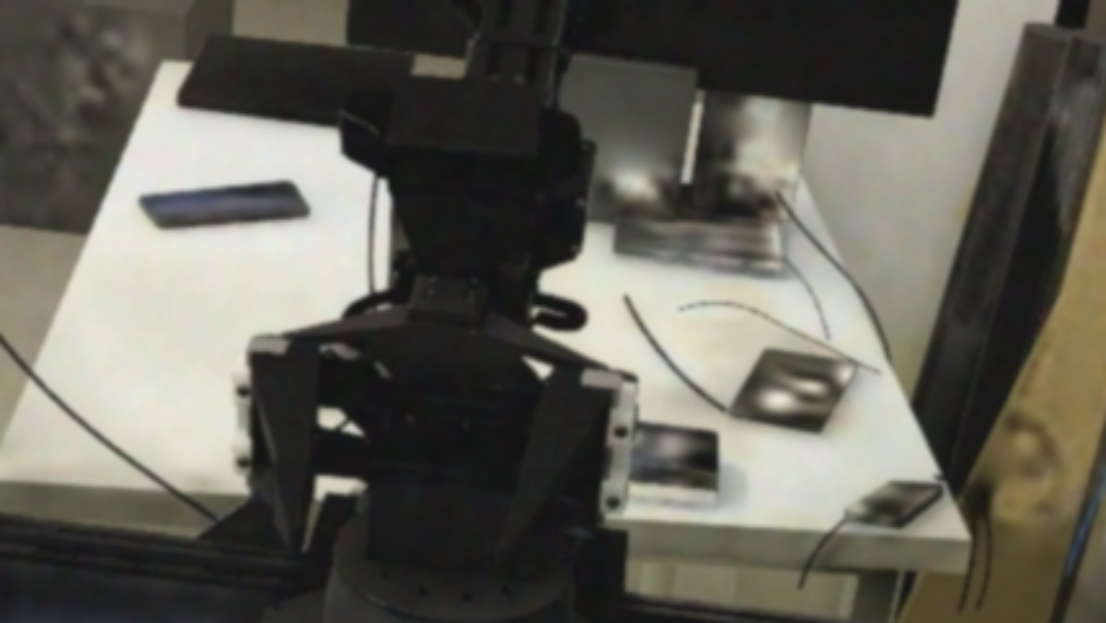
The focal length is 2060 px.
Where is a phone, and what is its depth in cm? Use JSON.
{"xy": [270, 195], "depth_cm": 178.6}
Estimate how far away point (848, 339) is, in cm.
165.3
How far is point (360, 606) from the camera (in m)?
1.010
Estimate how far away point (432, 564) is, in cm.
102.9
